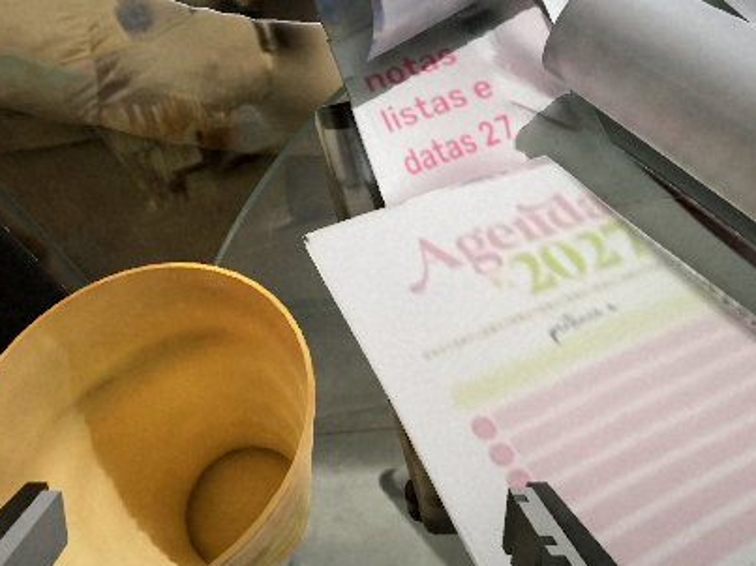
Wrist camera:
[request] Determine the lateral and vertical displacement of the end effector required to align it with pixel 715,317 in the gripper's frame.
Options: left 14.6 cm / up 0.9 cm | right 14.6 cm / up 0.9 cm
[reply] right 14.6 cm / up 0.9 cm
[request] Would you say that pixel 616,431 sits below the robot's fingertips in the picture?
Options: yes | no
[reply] no
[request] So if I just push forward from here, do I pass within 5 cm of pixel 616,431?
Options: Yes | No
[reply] No
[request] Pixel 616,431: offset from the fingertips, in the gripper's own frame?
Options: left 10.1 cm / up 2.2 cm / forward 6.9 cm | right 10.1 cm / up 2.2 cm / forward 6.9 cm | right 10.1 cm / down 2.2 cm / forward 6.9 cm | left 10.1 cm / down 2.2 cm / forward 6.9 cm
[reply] right 10.1 cm / down 2.2 cm / forward 6.9 cm
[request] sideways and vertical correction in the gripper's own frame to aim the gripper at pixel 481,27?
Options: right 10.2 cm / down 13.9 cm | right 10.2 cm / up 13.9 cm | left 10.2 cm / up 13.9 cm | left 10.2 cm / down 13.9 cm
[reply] right 10.2 cm / up 13.9 cm
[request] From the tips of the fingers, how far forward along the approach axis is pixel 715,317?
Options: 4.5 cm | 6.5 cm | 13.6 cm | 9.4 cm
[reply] 9.4 cm
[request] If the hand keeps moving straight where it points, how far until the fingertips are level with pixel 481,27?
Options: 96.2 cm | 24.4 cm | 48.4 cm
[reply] 24.4 cm
